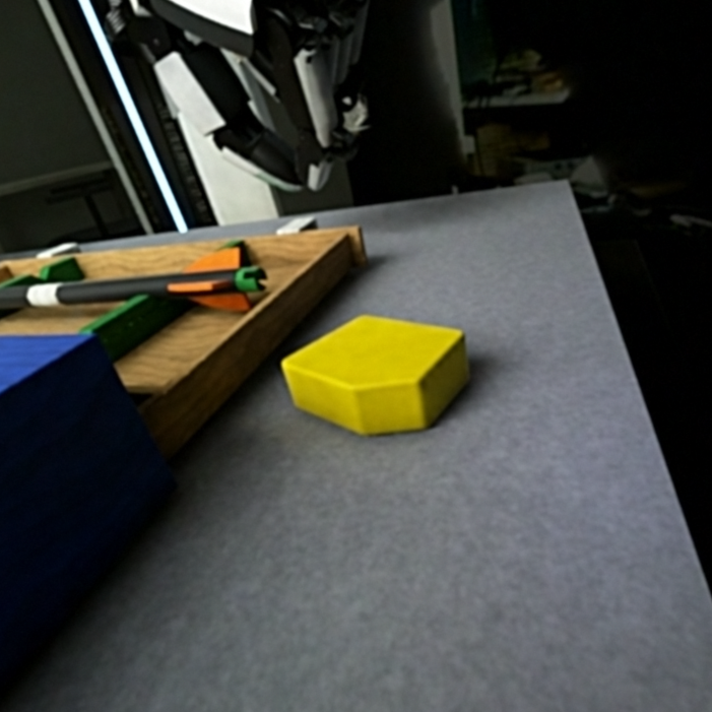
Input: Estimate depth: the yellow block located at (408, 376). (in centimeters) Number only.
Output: 13.3
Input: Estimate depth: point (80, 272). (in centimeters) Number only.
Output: 35.5
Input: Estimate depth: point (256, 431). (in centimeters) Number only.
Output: 16.0
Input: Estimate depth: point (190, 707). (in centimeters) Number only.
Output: 8.9
